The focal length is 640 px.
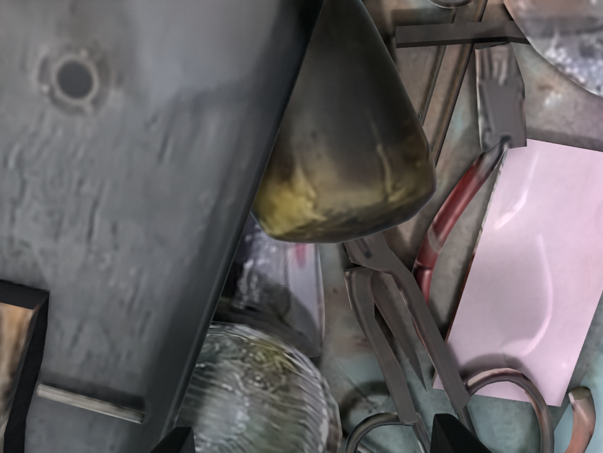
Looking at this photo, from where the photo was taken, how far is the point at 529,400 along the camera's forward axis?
0.27 metres

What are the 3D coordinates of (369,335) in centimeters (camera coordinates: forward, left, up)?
(25.0, -2.7, -4.3)

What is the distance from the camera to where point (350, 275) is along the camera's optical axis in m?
0.24

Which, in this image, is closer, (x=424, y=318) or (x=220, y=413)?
(x=424, y=318)

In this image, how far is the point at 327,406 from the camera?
24.8 centimetres

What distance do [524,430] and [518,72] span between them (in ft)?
0.51

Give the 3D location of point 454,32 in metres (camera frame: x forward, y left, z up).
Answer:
(0.223, -0.054, 0.068)

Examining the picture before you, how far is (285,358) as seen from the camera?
0.822ft

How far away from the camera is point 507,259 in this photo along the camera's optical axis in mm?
250

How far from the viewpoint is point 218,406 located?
0.27 m

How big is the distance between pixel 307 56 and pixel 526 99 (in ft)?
0.34

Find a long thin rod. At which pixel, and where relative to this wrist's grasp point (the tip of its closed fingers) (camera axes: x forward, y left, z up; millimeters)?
(438,144), offset (127, -49, 68)

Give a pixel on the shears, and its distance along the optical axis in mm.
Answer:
(453,385), 254 mm

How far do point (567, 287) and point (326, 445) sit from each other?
0.12m

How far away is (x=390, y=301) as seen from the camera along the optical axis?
0.838 ft

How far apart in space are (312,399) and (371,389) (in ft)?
0.10

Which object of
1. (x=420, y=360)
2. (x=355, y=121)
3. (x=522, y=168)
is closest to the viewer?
(x=355, y=121)

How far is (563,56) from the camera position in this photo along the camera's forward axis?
0.22 metres

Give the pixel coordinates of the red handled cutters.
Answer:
(509,107)

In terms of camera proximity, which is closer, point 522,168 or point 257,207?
point 257,207

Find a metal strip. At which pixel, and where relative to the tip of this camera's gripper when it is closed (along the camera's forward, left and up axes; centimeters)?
(429,33), offset (11.3, -4.3, 10.5)
